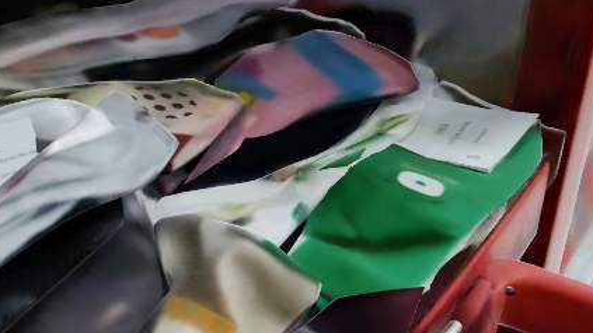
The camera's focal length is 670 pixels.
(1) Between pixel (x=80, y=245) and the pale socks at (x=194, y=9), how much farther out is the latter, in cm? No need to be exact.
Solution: ~24 centimetres
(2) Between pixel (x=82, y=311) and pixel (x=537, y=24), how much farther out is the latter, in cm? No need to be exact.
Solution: ~15 centimetres
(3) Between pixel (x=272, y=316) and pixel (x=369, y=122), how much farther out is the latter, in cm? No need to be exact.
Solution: ~14 centimetres
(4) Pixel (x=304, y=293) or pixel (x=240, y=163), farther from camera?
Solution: Pixel (x=240, y=163)
